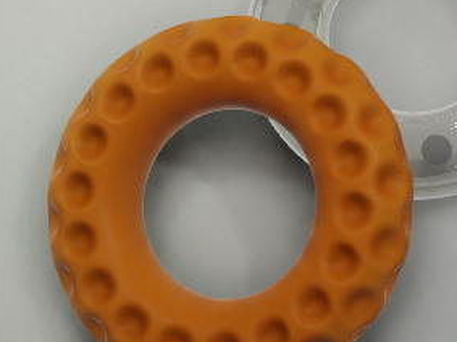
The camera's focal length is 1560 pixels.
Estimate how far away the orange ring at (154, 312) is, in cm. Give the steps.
Actual size ≈ 8.6 cm
Edge pixels: (48, 179), (413, 179)
Apparent size = 413 - 48 = 365 px
Depth = focal length · actual size / apparent size = 1560 · 8.6 / 365 = 36.8 cm
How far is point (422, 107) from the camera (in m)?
0.401
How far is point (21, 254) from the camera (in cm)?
38.6
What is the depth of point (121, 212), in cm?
36.6
